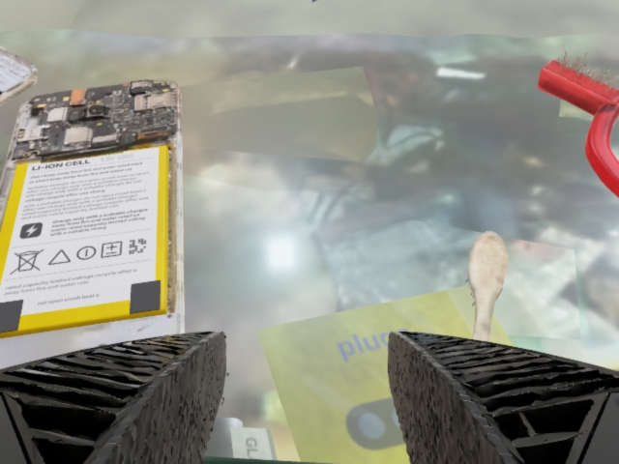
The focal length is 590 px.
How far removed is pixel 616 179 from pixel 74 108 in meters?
0.241

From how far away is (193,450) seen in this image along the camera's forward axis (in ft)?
0.318

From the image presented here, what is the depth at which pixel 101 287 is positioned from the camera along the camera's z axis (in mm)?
212

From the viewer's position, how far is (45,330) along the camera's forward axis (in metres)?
0.204

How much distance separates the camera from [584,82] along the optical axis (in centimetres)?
26.7

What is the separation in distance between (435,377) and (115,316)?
0.147 metres

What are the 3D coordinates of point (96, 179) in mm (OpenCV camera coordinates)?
(-90, -22, 248)

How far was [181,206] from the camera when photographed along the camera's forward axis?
24.2cm

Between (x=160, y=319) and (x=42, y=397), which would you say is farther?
(x=160, y=319)

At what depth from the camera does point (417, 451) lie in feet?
0.320

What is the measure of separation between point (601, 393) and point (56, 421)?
6.9 centimetres

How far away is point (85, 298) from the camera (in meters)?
0.210

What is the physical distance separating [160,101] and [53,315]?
0.120 m

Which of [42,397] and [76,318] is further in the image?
[76,318]

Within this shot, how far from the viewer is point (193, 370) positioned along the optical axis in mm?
96

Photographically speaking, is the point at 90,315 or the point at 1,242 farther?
the point at 1,242

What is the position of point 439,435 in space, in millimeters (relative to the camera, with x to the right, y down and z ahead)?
(19, 29, 84)
